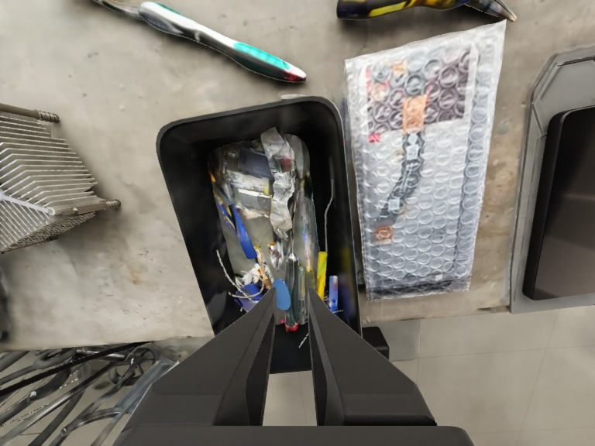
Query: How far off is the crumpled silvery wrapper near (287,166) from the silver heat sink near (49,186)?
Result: About 162 mm.
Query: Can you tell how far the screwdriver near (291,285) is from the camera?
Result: I'd estimate 165 mm.
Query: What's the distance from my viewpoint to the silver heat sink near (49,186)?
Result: Approximately 127 mm.
